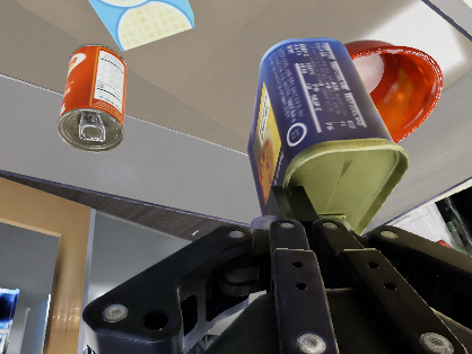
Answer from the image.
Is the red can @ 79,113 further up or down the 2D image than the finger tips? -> up
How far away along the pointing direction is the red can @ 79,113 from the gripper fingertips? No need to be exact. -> 6 inches
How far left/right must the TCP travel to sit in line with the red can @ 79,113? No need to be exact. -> 6 inches to the left
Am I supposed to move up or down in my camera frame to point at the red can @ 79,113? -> up
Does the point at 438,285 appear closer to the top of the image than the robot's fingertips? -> no
